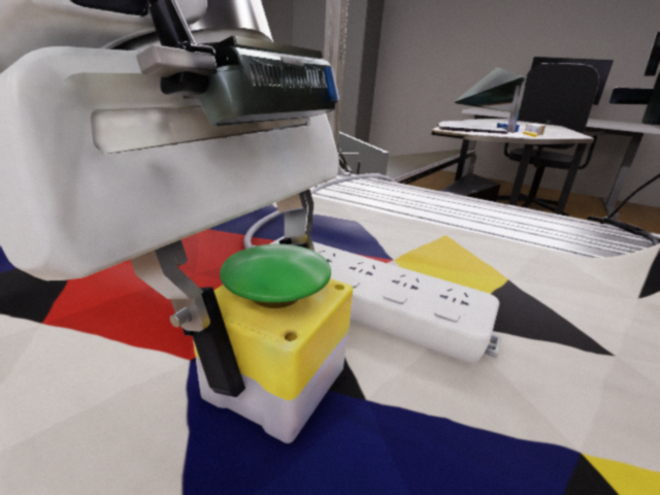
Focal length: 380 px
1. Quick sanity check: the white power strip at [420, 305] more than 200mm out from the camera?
Yes
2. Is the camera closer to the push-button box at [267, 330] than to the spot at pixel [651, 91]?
Yes
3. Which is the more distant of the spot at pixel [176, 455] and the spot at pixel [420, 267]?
spot at pixel [420, 267]
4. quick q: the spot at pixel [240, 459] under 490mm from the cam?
Yes
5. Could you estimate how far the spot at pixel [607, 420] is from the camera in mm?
242
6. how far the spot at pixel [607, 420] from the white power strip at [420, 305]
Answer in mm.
137
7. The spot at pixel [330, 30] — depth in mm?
695
